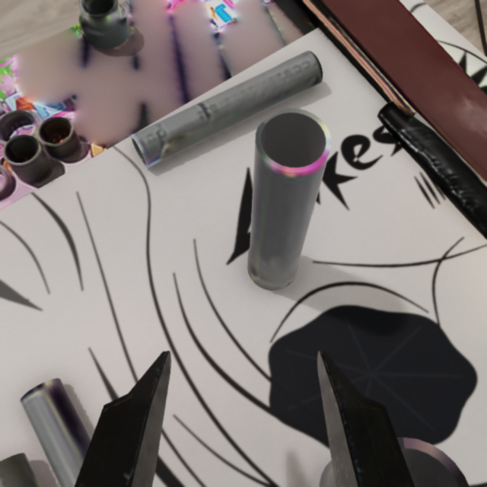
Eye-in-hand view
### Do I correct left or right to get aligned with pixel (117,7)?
Left

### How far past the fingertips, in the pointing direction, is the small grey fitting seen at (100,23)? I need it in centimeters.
21.4 centimetres

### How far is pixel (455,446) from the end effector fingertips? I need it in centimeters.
14.9 centimetres

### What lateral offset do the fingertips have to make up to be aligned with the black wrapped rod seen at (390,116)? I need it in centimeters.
Right: 9.2 centimetres

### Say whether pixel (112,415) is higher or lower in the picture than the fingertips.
Lower

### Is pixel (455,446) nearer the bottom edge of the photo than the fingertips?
Yes

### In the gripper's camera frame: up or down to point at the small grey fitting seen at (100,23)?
Up

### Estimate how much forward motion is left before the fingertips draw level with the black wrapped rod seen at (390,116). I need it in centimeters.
18.7 centimetres

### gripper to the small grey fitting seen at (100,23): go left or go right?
Left

